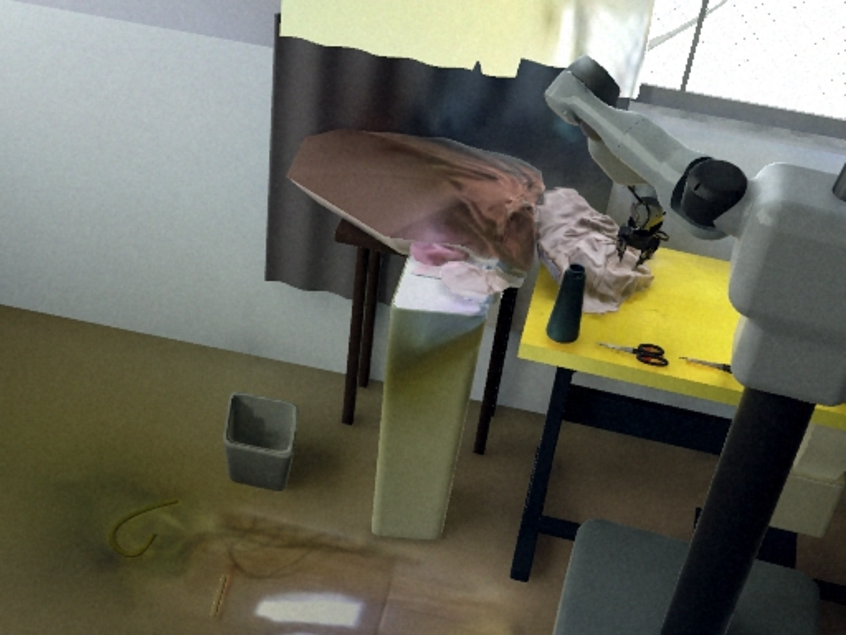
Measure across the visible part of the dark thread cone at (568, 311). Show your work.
Physical size ≈ 17.9 cm
Opposite edges: (559, 342), (584, 266)
Size in pixels = √((584 − 559)² + (342 − 266)²) = 80 px
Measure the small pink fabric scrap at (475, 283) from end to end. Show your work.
Physical size ≈ 14.6 cm
Opposite edges: (439, 274), (502, 291)
Size in pixels = √((502 − 439)² + (291 − 274)²) = 65 px
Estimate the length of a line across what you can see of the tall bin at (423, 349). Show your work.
Physical size ≈ 19.6 cm
Opposite edges: (381, 420), (464, 428)
Size in pixels = √((464 − 381)² + (428 − 420)²) = 83 px
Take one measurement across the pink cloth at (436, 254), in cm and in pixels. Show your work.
Physical size ≈ 13.7 cm
Opposite edges: (409, 251), (468, 259)
Size in pixels = √((468 − 409)² + (259 − 251)²) = 60 px
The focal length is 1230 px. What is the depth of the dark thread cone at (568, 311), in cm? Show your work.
Distance = focal length × physical size ÷ size in pixels = 1230 × 17.9 ÷ 80 = 275.2 cm
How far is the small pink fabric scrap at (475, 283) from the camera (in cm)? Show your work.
Distance = focal length × physical size ÷ size in pixels = 1230 × 14.6 ÷ 65 = 276.3 cm
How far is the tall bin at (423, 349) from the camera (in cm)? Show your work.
Distance = focal length × physical size ÷ size in pixels = 1230 × 19.6 ÷ 83 = 290.5 cm
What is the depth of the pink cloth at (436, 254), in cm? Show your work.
Distance = focal length × physical size ÷ size in pixels = 1230 × 13.7 ÷ 60 = 280.9 cm
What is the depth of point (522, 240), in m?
2.839
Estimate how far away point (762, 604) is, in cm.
275.4
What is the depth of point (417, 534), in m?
3.128
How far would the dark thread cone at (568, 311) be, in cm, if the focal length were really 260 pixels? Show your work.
Distance = focal length × physical size ÷ size in pixels = 260 × 17.9 ÷ 80 = 58.2 cm
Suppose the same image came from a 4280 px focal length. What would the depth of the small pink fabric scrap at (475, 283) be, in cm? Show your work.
Distance = focal length × physical size ÷ size in pixels = 4280 × 14.6 ÷ 65 = 961.4 cm
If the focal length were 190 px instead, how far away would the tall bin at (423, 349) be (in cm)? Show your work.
Distance = focal length × physical size ÷ size in pixels = 190 × 19.6 ÷ 83 = 44.9 cm
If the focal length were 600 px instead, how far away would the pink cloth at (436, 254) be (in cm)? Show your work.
Distance = focal length × physical size ÷ size in pixels = 600 × 13.7 ÷ 60 = 137.0 cm
